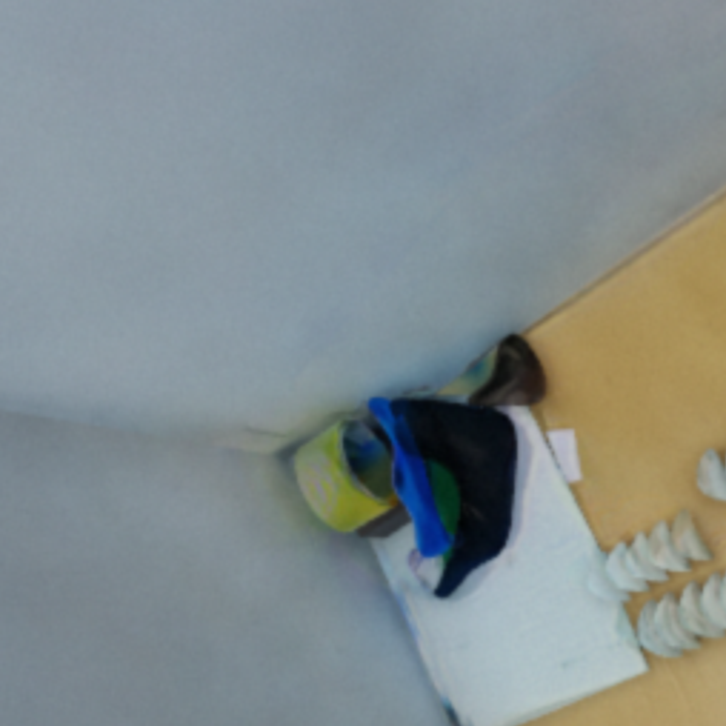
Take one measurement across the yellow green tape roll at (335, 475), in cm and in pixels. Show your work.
Actual size: about 8.2 cm
Edge pixels: (323, 433), (372, 519)
Size in pixels = sqrt((372 - 323)^2 + (519 - 433)^2) = 99 px
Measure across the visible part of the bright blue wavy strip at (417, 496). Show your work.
Actual size: about 14.7 cm
Edge pixels: (369, 399), (445, 551)
Size in pixels = sqrt((445 - 369)^2 + (551 - 399)^2) = 170 px
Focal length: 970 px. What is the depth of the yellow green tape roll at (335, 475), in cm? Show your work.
Distance from the camera = focal length * actual size / size in pixels = 970 * 8.2 / 99 = 80.3 cm
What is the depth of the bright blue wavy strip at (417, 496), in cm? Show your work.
Distance from the camera = focal length * actual size / size in pixels = 970 * 14.7 / 170 = 83.9 cm
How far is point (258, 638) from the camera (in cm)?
69.8
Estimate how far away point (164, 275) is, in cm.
57.7
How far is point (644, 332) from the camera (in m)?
0.782
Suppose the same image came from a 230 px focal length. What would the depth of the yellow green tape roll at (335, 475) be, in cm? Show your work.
Distance from the camera = focal length * actual size / size in pixels = 230 * 8.2 / 99 = 19.1 cm
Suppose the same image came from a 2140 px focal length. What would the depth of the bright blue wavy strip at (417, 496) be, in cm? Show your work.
Distance from the camera = focal length * actual size / size in pixels = 2140 * 14.7 / 170 = 185.0 cm
